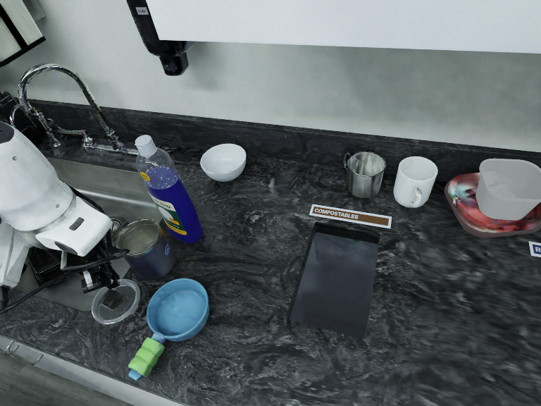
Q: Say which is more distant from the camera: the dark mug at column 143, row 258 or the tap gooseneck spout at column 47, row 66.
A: The tap gooseneck spout.
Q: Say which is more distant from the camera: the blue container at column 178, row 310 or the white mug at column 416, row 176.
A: The white mug.
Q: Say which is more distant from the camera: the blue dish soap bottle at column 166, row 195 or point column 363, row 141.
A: Point column 363, row 141.
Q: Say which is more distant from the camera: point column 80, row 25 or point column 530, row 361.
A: Point column 80, row 25.
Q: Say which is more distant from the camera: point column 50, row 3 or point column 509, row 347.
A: Point column 50, row 3.
